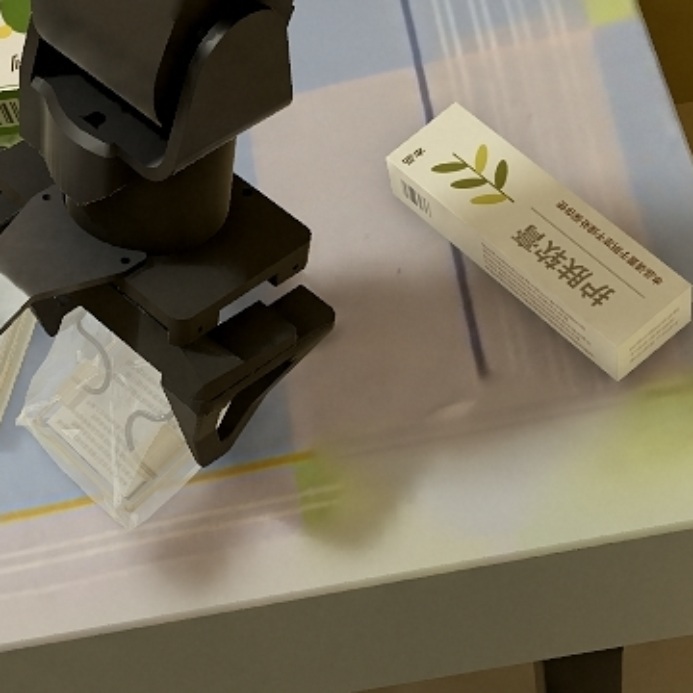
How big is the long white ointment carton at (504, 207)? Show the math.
Physical size ≈ 12.7 cm
Opposite edges: (415, 133), (665, 342)
Size in the image = sqrt((665 - 415)^2 + (342 - 133)^2) = 326 px
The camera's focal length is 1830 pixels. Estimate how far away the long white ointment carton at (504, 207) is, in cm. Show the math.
Distance from the camera = focal length * physical size / size in the image = 1830 * 12.7 / 326 = 71.3 cm
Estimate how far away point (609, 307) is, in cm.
66.1
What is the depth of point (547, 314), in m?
0.686
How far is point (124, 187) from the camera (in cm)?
59.4
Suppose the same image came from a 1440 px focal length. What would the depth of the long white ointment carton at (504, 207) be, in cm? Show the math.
Distance from the camera = focal length * physical size / size in the image = 1440 * 12.7 / 326 = 56.1 cm
